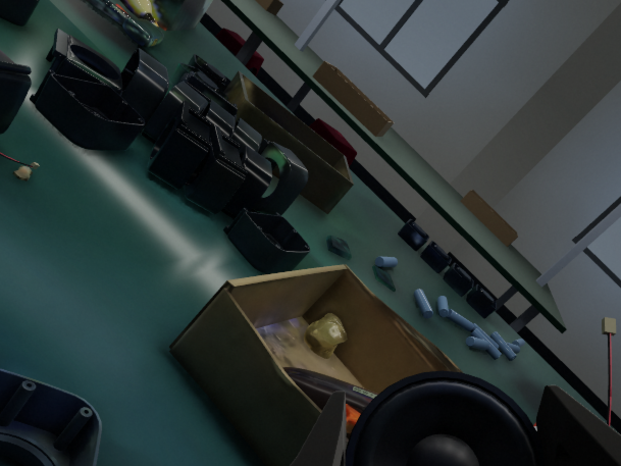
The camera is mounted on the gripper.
To be in line with the dark housing at 34,432, the fingertips should slide 6.9 in left.
Projected onto the approach axis, the distance from the fingertips to the dark housing at 34,432 comes to 2.6 in.
